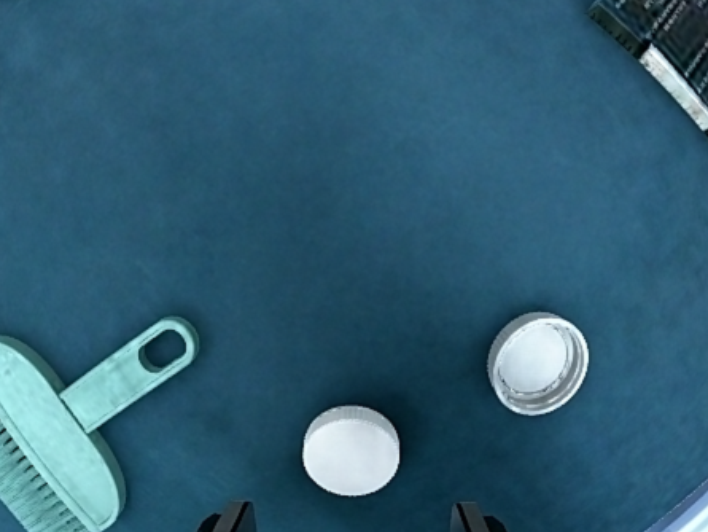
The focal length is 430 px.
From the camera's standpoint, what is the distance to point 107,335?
0.161 m

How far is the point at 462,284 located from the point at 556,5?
116 millimetres

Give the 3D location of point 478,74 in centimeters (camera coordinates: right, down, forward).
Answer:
(4.4, -6.9, 14.1)

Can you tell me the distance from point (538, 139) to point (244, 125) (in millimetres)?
106

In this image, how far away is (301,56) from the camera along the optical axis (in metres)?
0.141

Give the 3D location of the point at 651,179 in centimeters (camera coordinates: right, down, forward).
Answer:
(12.0, -3.8, 14.5)

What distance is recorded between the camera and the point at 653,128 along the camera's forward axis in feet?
0.463

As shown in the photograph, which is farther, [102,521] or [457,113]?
[102,521]

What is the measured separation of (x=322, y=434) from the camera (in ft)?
0.505

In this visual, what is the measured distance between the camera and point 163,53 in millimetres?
141

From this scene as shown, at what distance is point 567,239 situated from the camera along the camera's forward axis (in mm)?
150

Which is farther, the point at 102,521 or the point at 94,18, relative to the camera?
the point at 102,521

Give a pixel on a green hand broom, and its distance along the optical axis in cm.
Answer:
[19,384], 15.9 cm

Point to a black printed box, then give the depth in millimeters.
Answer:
(686,34), 121 millimeters

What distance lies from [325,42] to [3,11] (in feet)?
0.537

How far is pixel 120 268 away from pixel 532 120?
0.547ft

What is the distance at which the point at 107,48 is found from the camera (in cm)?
14.0

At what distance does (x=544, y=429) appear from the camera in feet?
0.539
